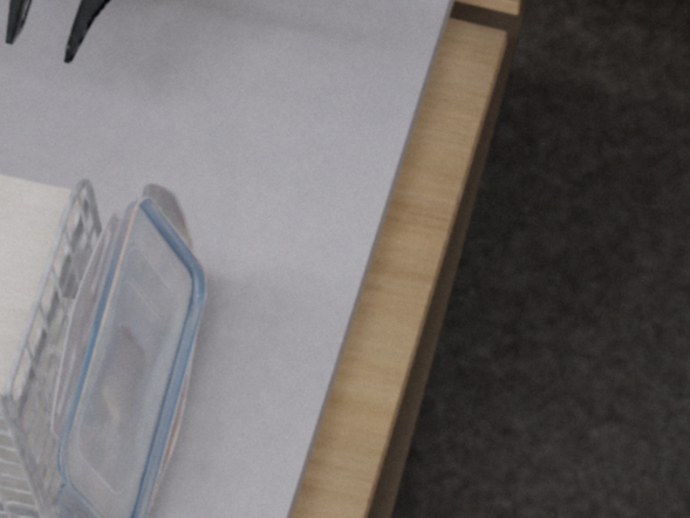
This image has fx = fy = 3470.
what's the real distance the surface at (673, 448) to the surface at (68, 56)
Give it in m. 0.81 meters
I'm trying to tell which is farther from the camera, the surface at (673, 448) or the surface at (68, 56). the surface at (673, 448)
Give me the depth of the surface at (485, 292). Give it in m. 2.91 meters
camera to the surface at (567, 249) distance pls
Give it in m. 2.92 meters
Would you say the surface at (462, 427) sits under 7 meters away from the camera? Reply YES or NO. YES
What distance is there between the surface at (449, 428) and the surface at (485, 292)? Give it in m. 0.13 meters
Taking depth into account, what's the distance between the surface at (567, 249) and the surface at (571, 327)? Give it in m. 0.07 meters
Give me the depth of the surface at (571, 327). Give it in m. 2.89 meters
